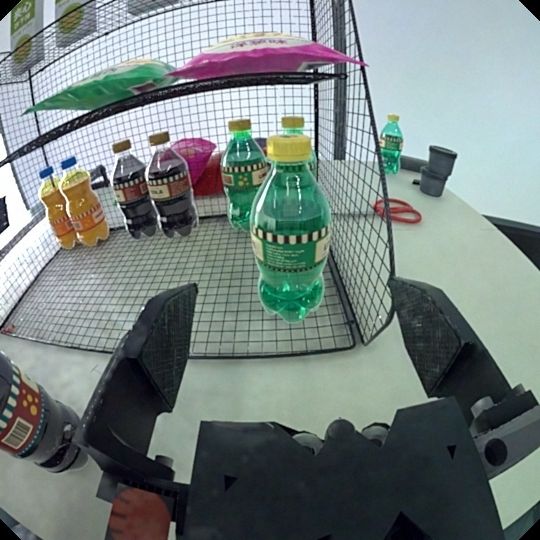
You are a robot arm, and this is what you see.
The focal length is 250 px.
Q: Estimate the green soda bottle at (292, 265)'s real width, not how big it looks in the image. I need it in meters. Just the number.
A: 0.057
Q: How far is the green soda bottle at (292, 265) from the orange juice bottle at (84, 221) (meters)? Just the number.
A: 0.365
